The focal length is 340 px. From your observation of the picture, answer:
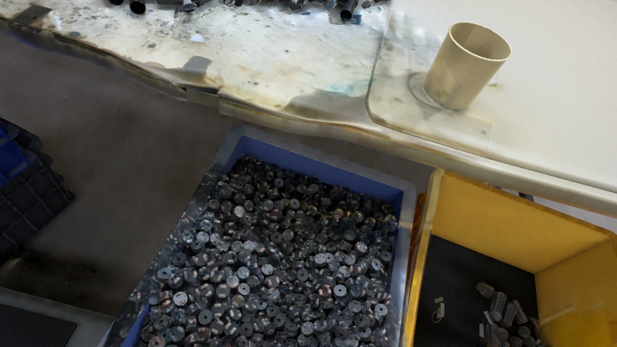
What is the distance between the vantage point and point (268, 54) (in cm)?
58.9

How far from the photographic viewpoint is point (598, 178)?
0.54 meters

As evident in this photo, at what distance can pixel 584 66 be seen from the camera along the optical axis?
748mm

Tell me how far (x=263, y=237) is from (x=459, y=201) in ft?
1.44

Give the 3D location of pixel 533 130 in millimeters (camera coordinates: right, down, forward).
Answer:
(385, -74, 580)

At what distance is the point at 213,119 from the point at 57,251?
2.417 feet

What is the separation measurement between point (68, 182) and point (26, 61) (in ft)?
2.35

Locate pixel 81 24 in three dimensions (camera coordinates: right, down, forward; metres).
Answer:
(-0.367, -0.241, 0.548)

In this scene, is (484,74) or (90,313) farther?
(90,313)

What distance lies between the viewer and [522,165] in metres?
0.53

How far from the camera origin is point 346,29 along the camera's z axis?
681mm

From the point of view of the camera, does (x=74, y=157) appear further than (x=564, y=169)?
Yes

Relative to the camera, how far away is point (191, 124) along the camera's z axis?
56.58 inches

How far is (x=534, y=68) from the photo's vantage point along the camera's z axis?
0.70 m

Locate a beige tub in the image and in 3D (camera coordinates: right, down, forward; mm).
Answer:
[464,80], at (241, -143, 523)

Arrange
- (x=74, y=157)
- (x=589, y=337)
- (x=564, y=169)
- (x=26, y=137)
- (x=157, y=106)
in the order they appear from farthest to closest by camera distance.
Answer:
1. (x=157, y=106)
2. (x=74, y=157)
3. (x=26, y=137)
4. (x=589, y=337)
5. (x=564, y=169)

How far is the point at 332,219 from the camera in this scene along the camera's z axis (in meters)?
0.61

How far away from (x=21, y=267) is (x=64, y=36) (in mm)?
838
